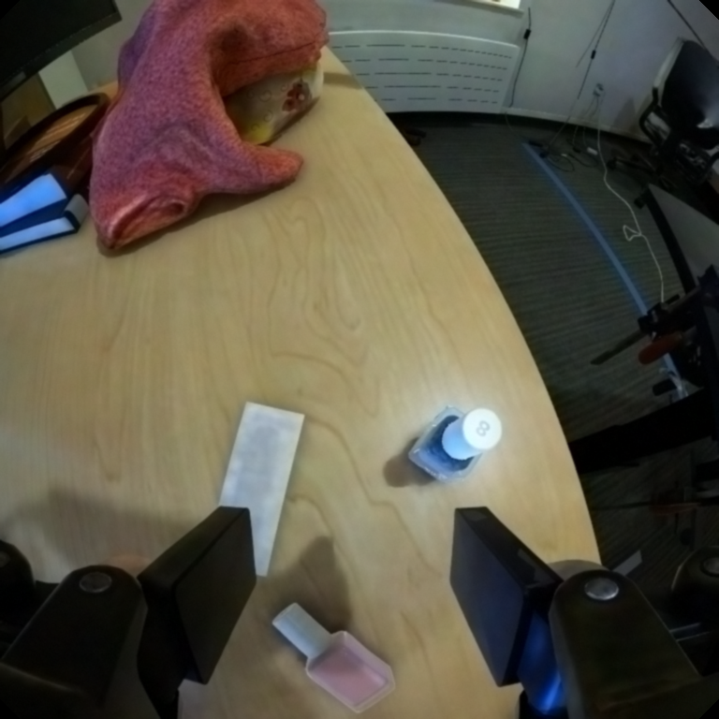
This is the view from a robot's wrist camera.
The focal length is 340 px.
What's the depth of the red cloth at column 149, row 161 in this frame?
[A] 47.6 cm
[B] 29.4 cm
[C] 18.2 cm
[C] 18.2 cm
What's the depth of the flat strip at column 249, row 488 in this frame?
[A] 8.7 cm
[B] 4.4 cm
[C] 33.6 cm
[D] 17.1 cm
[D] 17.1 cm
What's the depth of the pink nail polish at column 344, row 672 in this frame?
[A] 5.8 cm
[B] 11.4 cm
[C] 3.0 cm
[B] 11.4 cm
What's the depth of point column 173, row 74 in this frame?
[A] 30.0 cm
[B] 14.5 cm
[B] 14.5 cm
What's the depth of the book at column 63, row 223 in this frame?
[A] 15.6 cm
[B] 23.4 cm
[B] 23.4 cm
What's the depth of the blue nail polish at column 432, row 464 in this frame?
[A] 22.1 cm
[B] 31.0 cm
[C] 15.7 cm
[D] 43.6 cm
[C] 15.7 cm
